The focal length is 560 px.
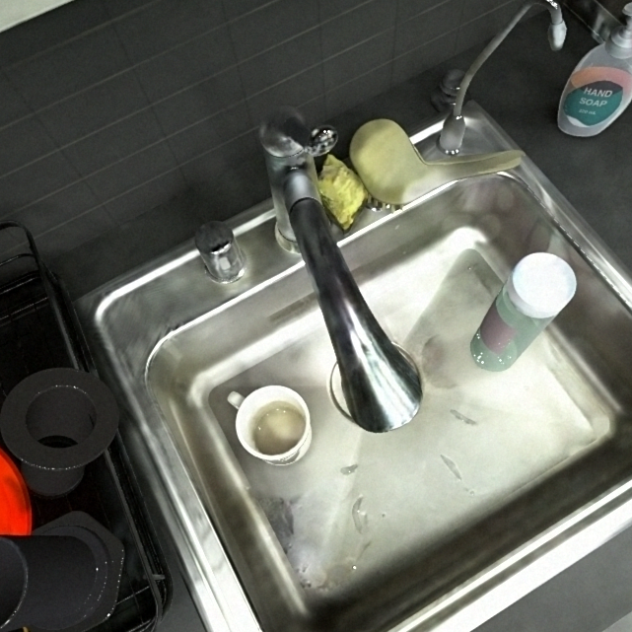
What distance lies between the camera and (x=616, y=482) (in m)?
0.542

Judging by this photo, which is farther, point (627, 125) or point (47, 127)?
point (627, 125)

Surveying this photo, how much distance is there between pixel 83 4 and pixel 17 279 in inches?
11.49

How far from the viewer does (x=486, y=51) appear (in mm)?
540

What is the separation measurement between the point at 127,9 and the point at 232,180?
244mm

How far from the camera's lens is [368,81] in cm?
69.3

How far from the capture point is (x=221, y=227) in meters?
0.588

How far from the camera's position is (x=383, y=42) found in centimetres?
65.1

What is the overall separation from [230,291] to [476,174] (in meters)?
0.312

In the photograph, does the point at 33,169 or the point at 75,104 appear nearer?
the point at 75,104

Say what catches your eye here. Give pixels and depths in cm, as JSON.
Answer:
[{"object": "white cup", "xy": [276, 434], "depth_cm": 68.1}, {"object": "dark grey flanged tube", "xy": [39, 394], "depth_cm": 42.7}, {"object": "dark grey hollow cylinder", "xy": [59, 599], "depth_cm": 40.9}, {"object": "soap bottle", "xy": [616, 78], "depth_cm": 59.1}, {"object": "yellow sponge", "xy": [338, 206], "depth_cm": 62.1}, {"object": "black dish rack", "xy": [121, 493], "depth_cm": 43.8}]

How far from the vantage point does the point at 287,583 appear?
2.043 ft

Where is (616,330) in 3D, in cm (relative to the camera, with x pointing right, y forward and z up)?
(34.2, 63.4, -1.7)

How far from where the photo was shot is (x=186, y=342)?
2.138 ft

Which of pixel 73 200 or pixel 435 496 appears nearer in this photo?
pixel 73 200

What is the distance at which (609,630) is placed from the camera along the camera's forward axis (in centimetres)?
122.3

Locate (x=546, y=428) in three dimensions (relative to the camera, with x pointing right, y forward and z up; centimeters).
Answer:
(27.9, 67.3, -13.6)

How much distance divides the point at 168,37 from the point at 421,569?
59.9 cm
